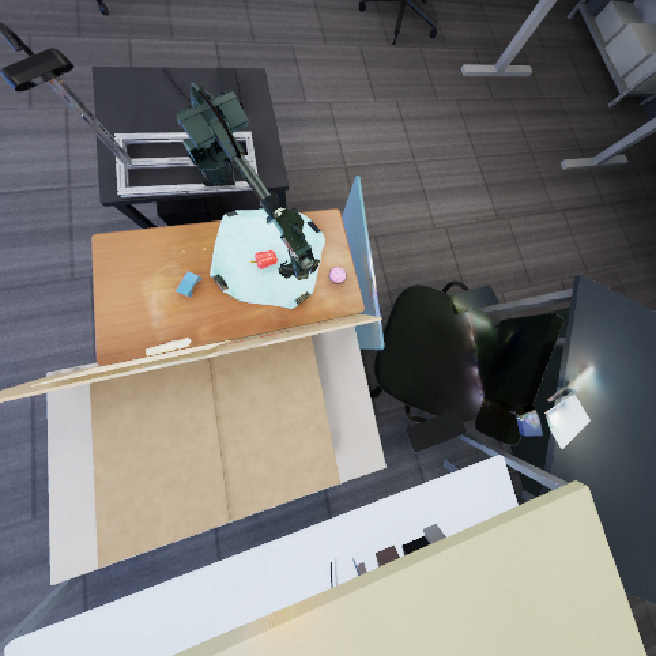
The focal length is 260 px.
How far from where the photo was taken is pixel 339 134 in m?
1.543

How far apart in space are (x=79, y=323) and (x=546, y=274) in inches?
107.03

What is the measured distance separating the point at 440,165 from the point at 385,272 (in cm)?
91.5

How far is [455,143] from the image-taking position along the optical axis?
162.7 cm

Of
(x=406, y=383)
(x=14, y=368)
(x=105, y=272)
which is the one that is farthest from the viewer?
(x=14, y=368)

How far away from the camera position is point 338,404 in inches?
33.67

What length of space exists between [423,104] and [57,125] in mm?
2254

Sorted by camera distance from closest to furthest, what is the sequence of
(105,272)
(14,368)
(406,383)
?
(105,272) < (406,383) < (14,368)

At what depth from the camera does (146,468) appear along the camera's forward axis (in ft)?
2.200

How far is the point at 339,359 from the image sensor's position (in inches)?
34.02

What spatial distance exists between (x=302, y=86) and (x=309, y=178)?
0.704m

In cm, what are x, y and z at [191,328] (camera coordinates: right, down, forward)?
(-34.5, -1.0, 71.9)

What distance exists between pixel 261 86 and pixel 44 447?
5.650ft

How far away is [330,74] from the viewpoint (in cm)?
156.7

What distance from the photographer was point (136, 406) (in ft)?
2.215

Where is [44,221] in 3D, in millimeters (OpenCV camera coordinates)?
(-1395, -555, 1353)

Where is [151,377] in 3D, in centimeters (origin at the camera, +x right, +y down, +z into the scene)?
(-40.8, 10.6, 68.1)

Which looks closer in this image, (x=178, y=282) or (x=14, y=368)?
(x=178, y=282)

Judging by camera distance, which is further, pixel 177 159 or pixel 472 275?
pixel 472 275

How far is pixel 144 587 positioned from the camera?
131.8 centimetres

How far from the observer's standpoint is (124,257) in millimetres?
714

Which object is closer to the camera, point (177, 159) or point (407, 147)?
point (177, 159)

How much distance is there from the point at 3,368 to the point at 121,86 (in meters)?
1.315
